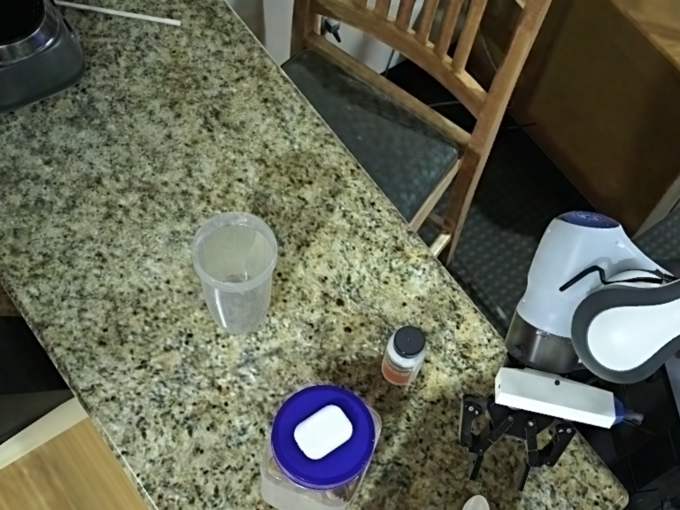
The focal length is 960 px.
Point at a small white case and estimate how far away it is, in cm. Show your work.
Pixel: (327, 421)
Edge pixels: (300, 447), (346, 417)
Span in pixels = √((346 - 300)² + (447 - 417)²) = 55 px
Real span ≈ 5.9 cm
Distance = focal length × real span / span in pixels = 960 × 5.9 / 55 = 103.0 cm
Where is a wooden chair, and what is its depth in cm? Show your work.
Pixel: (405, 144)
Edge pixels: (289, 53), (496, 133)
Span in pixels = √((496 - 289)² + (133 - 53)²) = 222 px
Real span ≈ 45.4 cm
Distance = focal length × real span / span in pixels = 960 × 45.4 / 222 = 196.3 cm
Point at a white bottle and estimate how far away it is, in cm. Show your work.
Pixel: (391, 369)
Edge pixels: (384, 355), (420, 366)
Span in pixels = √((420 - 384)² + (366 - 355)²) = 38 px
Real span ≈ 4.9 cm
Distance = focal length × real span / span in pixels = 960 × 4.9 / 38 = 123.8 cm
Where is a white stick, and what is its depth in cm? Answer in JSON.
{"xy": [68, 3], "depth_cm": 145.9}
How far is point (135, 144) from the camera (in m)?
1.378
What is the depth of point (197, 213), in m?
1.347
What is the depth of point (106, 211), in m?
1.325
